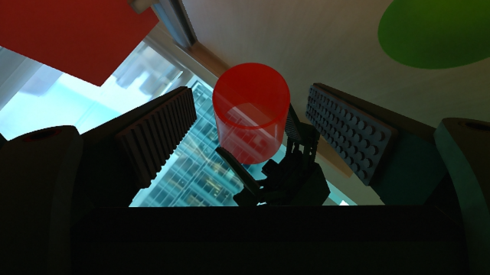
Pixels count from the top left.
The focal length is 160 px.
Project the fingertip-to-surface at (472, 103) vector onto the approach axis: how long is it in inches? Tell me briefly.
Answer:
Approx. 4.1 inches.
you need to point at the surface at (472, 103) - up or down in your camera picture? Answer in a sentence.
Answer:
Go down to aim at the surface at (472, 103).
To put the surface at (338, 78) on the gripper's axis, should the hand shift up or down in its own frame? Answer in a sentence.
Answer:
It's down in the gripper's frame.
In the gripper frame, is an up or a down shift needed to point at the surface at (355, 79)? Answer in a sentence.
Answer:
Go down.
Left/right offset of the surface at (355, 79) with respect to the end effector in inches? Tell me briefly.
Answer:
About 8.3 inches to the right.
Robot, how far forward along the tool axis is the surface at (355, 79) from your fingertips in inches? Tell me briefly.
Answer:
Around 8.7 inches to go.
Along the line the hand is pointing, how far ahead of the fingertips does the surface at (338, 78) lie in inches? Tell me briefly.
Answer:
9.8 inches along the approach axis.
